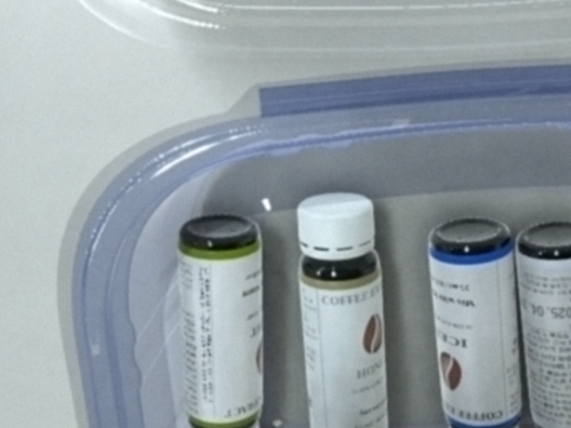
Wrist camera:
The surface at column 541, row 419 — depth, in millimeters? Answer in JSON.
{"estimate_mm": 239}
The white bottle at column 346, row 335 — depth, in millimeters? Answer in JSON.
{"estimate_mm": 225}
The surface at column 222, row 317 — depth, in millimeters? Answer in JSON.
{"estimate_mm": 224}
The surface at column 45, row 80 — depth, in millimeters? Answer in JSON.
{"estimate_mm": 231}
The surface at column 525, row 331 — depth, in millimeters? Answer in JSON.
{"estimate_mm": 234}
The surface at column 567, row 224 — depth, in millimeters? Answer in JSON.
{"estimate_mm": 231}
